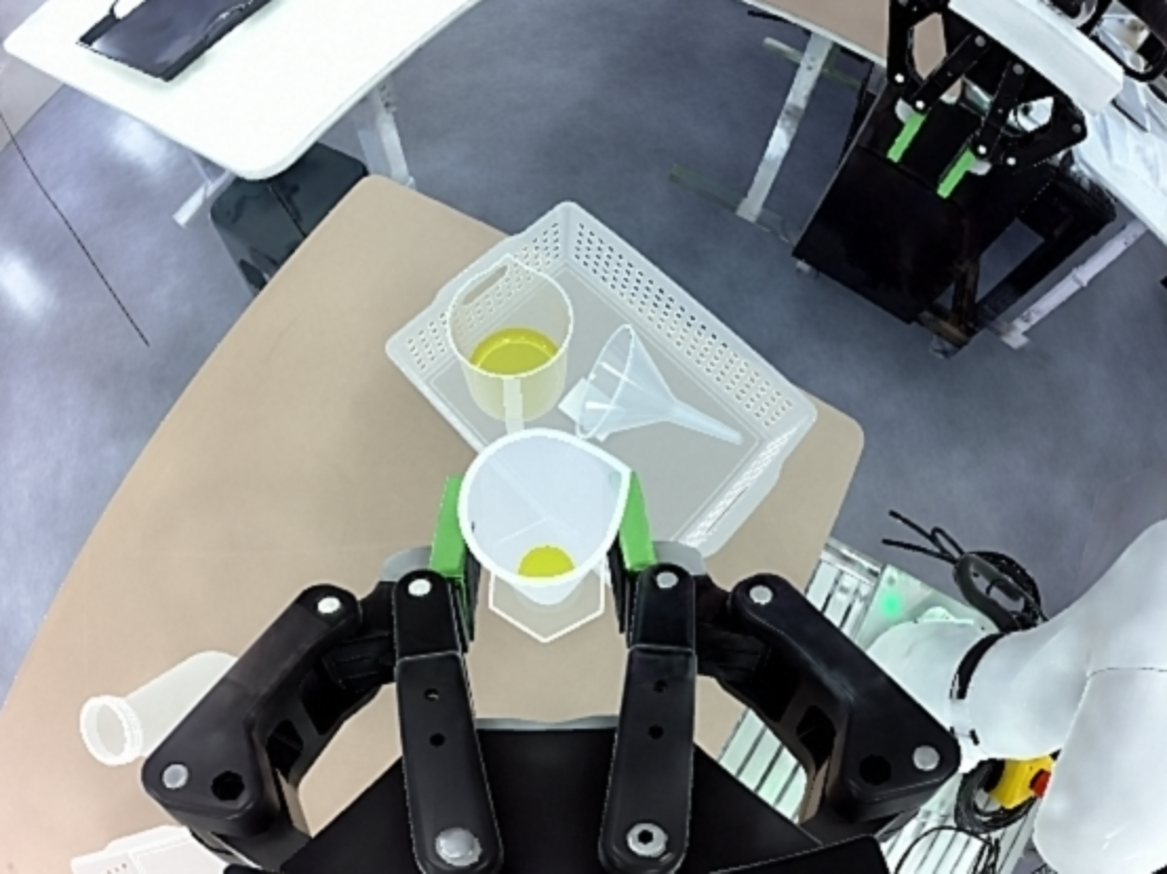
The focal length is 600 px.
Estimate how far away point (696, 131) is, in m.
1.85
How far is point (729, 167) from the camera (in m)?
1.79
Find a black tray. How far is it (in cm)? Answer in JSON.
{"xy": [196, 5], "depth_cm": 82.1}
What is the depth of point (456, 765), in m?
0.07
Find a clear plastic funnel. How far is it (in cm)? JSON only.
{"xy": [633, 390], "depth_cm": 44.1}
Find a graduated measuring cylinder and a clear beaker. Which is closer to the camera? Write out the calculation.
Graduated measuring cylinder: at (536, 550), depth ~ 30.4 cm
Clear beaker: at (502, 306), depth ~ 49.0 cm
Compare the depths: 30.4 < 49.0
Closer: graduated measuring cylinder
